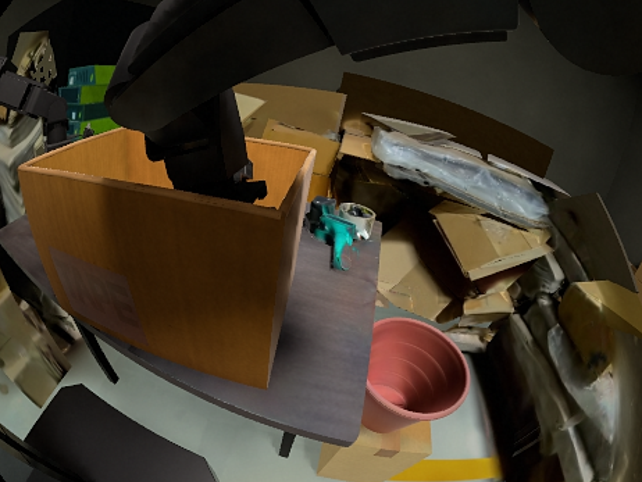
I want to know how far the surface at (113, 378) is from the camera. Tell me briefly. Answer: It's roughly 0.807 m from the lens.
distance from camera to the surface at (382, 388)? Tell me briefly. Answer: Close to 0.664 m.
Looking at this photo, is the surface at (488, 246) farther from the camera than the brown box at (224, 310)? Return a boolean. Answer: True
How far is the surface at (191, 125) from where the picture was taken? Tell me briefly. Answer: About 0.179 m.
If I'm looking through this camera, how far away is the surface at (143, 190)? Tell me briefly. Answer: Roughly 0.178 m.
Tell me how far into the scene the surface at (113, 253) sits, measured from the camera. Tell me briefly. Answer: The camera is 0.213 m from the surface at (113, 253).
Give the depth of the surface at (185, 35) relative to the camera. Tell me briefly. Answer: I'd say 0.088 m.
